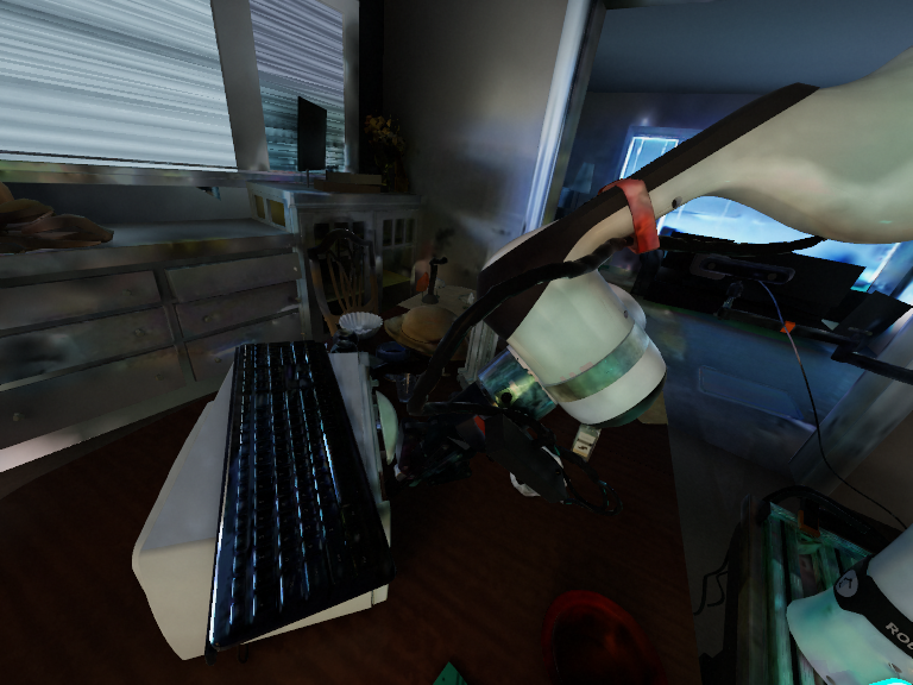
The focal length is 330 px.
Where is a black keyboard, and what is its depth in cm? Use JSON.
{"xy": [279, 573], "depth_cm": 27.9}
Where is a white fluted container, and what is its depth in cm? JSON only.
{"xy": [353, 322], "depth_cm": 114.6}
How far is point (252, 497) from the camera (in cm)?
33.2
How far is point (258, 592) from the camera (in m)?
0.264
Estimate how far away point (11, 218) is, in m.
1.144
